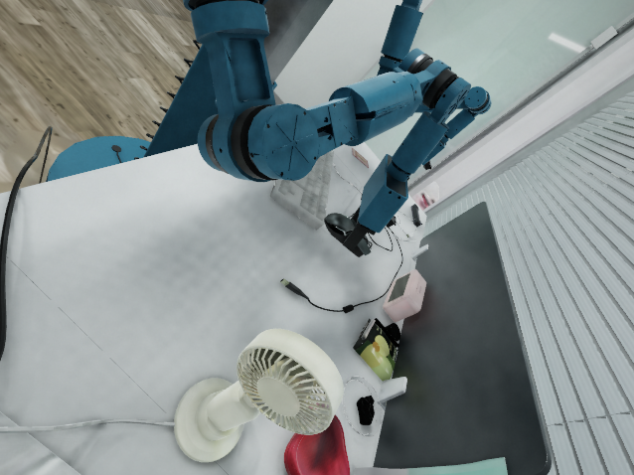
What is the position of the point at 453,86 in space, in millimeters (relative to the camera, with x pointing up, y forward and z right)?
(213, 438, 193)

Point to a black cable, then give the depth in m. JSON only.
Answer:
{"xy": [2, 343], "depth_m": 0.256}

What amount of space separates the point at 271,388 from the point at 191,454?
0.16 m

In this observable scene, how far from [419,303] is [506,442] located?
13.95 inches

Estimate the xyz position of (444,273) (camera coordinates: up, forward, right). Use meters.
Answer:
(-0.089, 0.767, 0.316)

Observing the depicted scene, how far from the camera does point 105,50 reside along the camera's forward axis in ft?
5.46

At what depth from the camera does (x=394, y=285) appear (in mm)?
786

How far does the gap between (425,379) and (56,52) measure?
1.99 meters

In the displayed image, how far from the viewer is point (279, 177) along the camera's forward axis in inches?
12.12

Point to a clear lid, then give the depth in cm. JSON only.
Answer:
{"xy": [372, 389], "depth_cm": 55.1}

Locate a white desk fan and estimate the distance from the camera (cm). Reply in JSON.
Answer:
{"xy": [206, 428], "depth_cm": 32.3}

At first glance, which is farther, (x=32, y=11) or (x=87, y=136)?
(x=32, y=11)

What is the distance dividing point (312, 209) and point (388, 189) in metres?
0.23

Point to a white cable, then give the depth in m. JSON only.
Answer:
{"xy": [43, 429], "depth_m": 0.229}

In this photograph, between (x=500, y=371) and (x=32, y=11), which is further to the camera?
(x=32, y=11)

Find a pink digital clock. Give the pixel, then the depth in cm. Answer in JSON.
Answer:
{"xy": [409, 291], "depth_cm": 69.1}

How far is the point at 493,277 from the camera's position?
611 millimetres

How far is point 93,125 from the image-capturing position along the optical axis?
53.66 inches

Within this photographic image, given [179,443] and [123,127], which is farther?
[123,127]

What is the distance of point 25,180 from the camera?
1.06m

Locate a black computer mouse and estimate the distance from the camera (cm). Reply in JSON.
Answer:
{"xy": [341, 223], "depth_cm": 62.1}

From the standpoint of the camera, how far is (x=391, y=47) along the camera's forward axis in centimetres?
91.1

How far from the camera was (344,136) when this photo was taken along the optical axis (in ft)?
1.16
